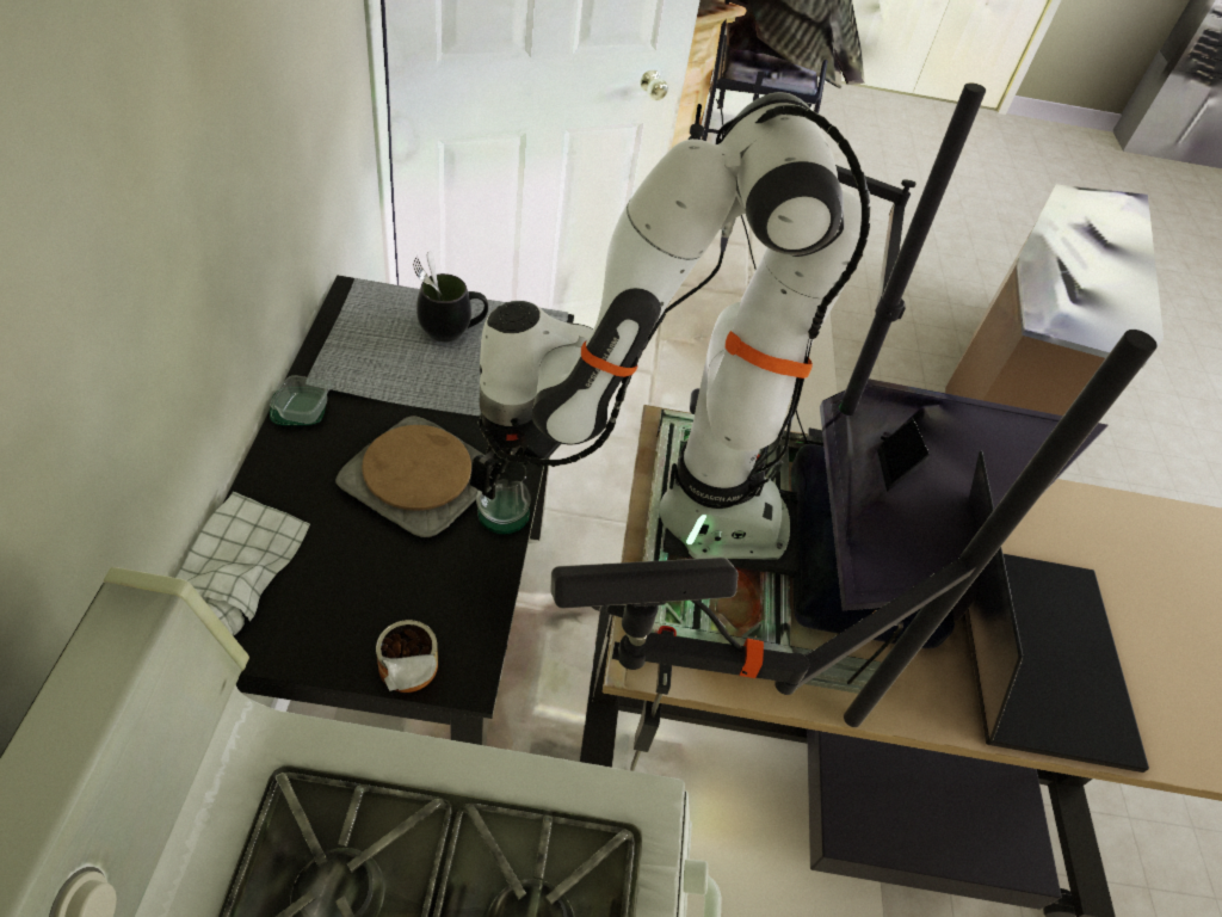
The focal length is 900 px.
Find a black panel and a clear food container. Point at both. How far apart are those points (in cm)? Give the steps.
Black panel: pixel (1035, 700), depth ≈ 141.8 cm
Clear food container: pixel (306, 402), depth ≈ 162.6 cm
Offset across the image ≈ 131.3 cm
Depth offset = 162.6 - 141.8 = 20.8 cm
Straight-line distance = √(offset across the image² + depth offset²) = √(131.3² + 20.8²) = 132.9 cm
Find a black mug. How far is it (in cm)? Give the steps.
Position in the image: (456, 318)
Edges: (420, 325), (467, 290)
Size in the image = √((467 - 420)² + (325 - 290)²) = 59 px
Actual size ≈ 11.7 cm
Distance from the camera = focal length × actual size / size in the image = 900 × 11.7 / 59 = 178.5 cm
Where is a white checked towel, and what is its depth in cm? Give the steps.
Position in the image: (253, 547)
Edges: (199, 532), (271, 580)
Size in the image = √((271 - 199)² + (580 - 532)²) = 87 px
Actual size ≈ 13.9 cm
Distance from the camera = focal length × actual size / size in the image = 900 × 13.9 / 87 = 143.8 cm
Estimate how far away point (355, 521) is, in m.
1.481
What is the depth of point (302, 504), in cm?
148.9
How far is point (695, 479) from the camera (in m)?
1.400
